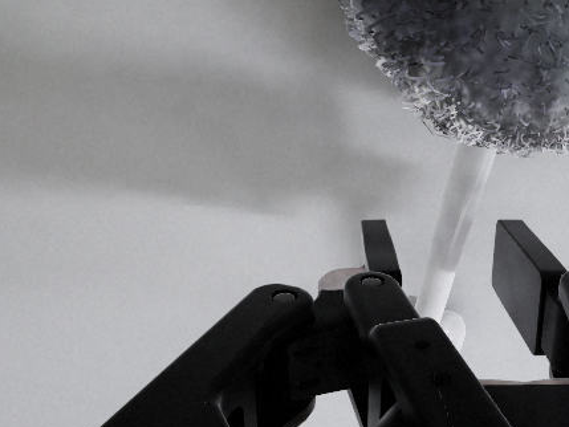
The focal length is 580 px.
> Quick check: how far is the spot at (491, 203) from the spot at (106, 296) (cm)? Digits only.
14.4
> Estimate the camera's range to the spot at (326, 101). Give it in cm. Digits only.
16.7
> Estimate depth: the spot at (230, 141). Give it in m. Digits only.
0.176
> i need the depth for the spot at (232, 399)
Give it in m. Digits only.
0.097
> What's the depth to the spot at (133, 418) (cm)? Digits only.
8.7
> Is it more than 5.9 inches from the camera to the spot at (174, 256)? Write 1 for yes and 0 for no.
1
